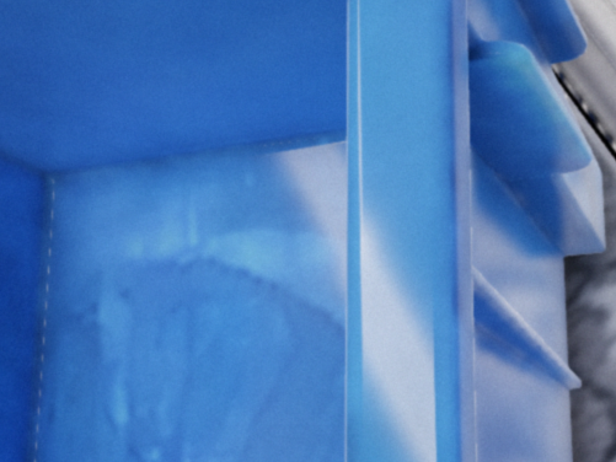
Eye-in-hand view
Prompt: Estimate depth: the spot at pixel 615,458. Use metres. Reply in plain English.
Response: The spot at pixel 615,458 sits about 0.204 metres away.

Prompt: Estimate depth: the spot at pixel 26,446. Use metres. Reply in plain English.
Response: The spot at pixel 26,446 sits about 0.255 metres away.

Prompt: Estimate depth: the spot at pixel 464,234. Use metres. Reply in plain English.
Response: The spot at pixel 464,234 sits about 0.109 metres away.

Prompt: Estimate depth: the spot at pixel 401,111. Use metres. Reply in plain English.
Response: The spot at pixel 401,111 sits about 0.111 metres away.

